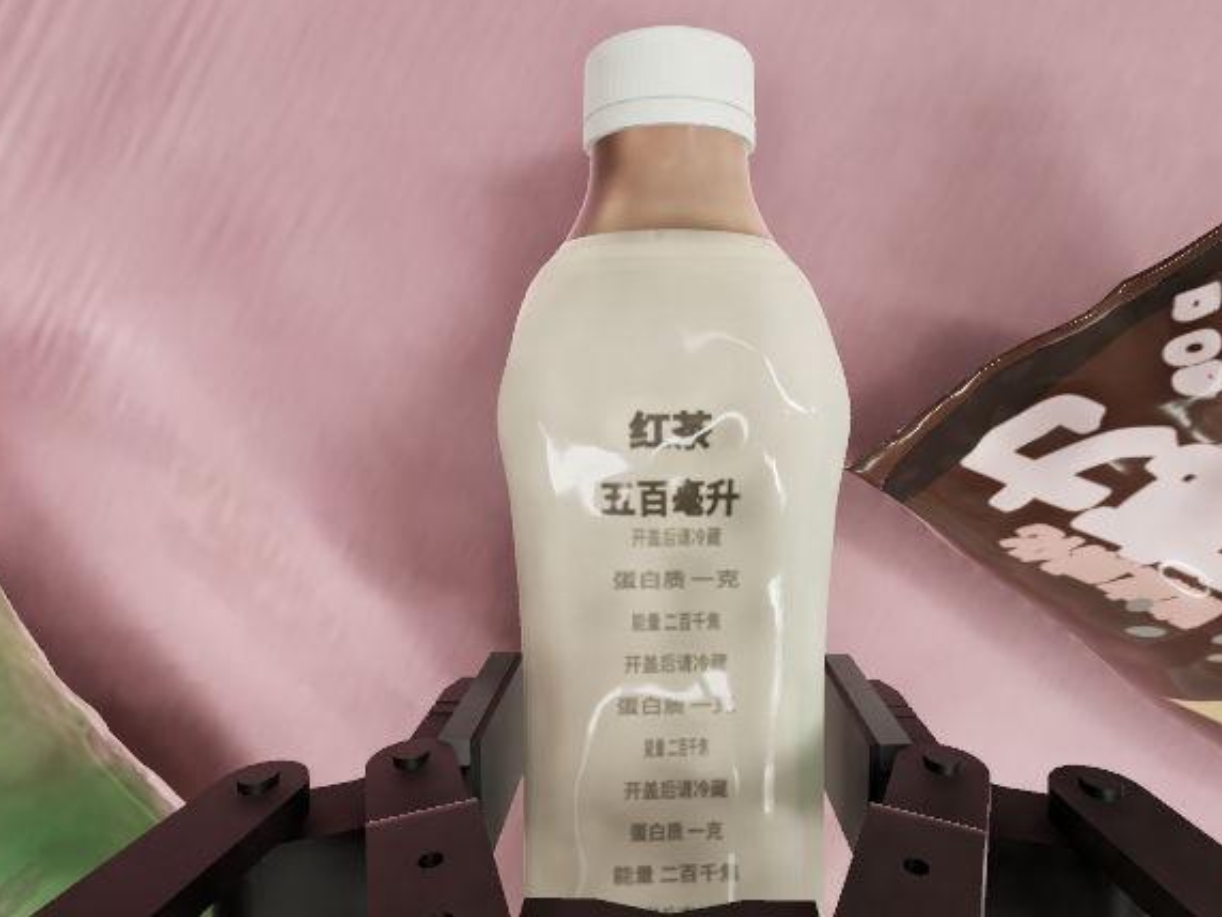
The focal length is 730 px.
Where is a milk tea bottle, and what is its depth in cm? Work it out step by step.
Pixel: (661, 323)
Opposite edges: (512, 515), (834, 523)
Size in pixels = √((834 - 512)² + (523 - 515)²) = 322 px
True size ≈ 5.0 cm
Distance from the camera = focal length · true size / size in pixels = 730 · 5.0 / 322 = 11.3 cm
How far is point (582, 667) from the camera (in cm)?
11.0
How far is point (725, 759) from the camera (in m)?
0.112
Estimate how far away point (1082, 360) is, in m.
0.131
